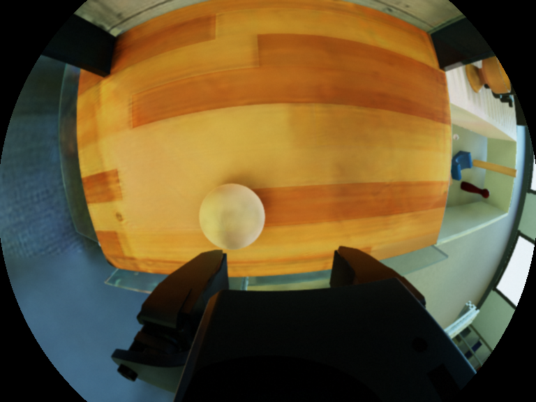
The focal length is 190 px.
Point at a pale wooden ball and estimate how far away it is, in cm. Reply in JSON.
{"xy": [223, 224], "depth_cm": 9.6}
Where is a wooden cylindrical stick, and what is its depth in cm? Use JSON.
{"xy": [475, 162], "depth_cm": 20.8}
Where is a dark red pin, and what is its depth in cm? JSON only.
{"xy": [465, 186], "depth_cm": 21.7}
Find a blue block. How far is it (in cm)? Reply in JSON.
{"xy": [465, 159], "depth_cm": 19.5}
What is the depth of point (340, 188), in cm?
13.5
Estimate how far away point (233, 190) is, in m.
0.104
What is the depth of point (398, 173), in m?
0.132
